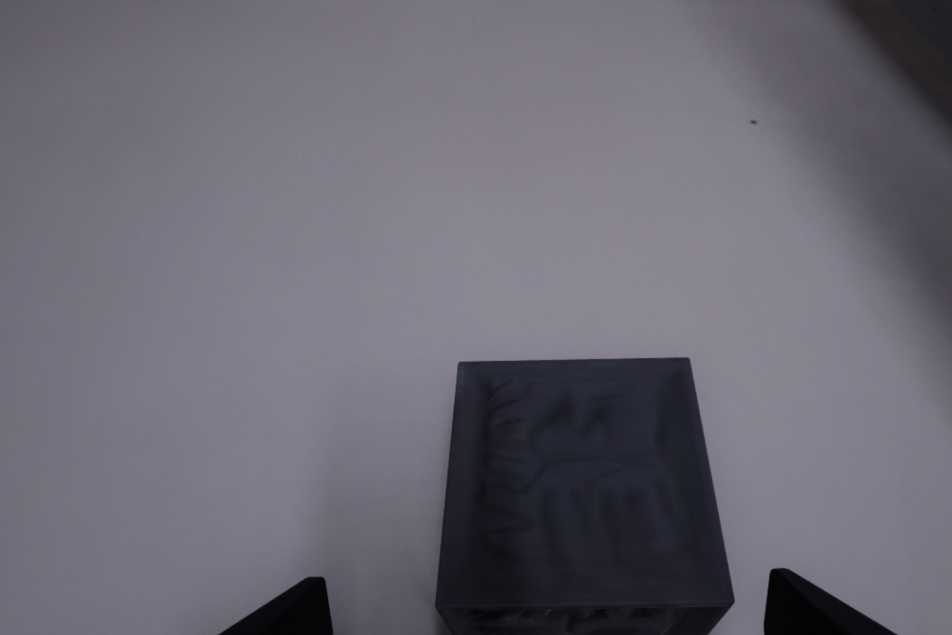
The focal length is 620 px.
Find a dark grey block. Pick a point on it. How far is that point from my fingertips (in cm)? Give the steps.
Where the fingertips would meet: at (548, 601), depth ≈ 11.0 cm
Dark grey block: at (626, 536), depth ≈ 11.8 cm
Forward = object depth − fingertip depth = 11.8 − 11.0 = 0.8 cm
Right of the fingertips ≈ 1.5 cm
Down from the fingertips ≈ -0.9 cm
Distance = √(forward² + right² + down²) = √(0.8² + 1.5² + (-0.9)²) = 1.9 cm
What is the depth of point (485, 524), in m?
0.12
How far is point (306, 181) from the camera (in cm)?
26.7
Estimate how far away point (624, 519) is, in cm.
12.0
